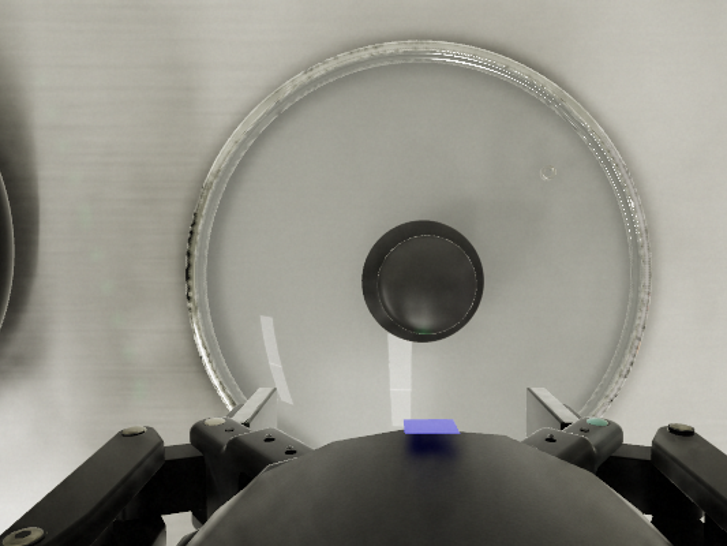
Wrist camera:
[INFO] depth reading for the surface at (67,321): 28.8 cm.
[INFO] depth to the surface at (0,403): 29.2 cm.
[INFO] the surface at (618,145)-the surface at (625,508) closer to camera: The surface at (625,508).
